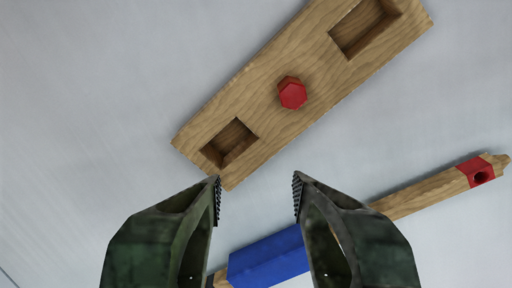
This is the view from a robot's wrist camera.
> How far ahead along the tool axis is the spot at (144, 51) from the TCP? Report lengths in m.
about 0.084 metres
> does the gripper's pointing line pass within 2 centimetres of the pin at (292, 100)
no
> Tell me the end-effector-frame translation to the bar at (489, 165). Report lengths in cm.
right 18.8 centimetres, down 2.3 centimetres, forward 5.8 centimetres
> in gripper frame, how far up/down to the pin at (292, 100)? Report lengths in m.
up 0.038 metres
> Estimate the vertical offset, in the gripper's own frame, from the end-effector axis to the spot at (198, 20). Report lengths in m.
up 0.083 metres
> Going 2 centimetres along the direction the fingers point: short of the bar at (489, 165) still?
yes
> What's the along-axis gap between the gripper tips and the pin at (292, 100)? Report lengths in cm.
about 3.5 centimetres
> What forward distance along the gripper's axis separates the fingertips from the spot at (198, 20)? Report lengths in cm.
about 8.4 centimetres
